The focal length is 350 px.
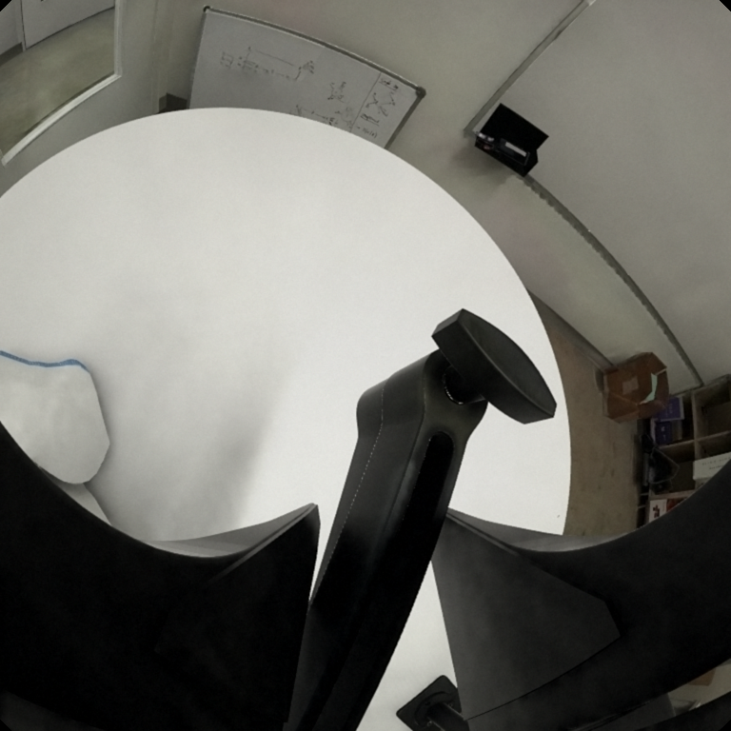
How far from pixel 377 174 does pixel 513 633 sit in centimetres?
53.7

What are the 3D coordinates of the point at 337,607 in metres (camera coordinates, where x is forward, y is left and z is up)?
(0.073, 0.007, -0.061)

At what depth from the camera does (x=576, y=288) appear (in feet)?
4.686

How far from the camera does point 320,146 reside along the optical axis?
0.442 m

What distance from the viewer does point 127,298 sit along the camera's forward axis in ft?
0.927

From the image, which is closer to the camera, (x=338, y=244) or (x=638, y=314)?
(x=338, y=244)

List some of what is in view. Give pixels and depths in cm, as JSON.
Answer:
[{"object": "black metal stand", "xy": [455, 381], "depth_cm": 9.2}]

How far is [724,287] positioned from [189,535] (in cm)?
197.9

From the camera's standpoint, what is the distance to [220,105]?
3.549 ft

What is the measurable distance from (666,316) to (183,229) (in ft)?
6.369

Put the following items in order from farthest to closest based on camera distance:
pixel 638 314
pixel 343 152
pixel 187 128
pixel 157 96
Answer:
pixel 638 314 > pixel 157 96 > pixel 343 152 > pixel 187 128

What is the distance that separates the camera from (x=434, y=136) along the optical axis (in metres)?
1.064

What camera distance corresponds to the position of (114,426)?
249mm

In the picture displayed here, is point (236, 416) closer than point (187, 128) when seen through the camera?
Yes

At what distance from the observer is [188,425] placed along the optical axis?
27.9 centimetres

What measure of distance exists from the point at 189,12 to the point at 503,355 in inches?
64.66

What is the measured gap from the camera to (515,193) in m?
1.152

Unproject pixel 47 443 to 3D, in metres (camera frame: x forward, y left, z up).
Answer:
(0.186, 0.244, -0.060)
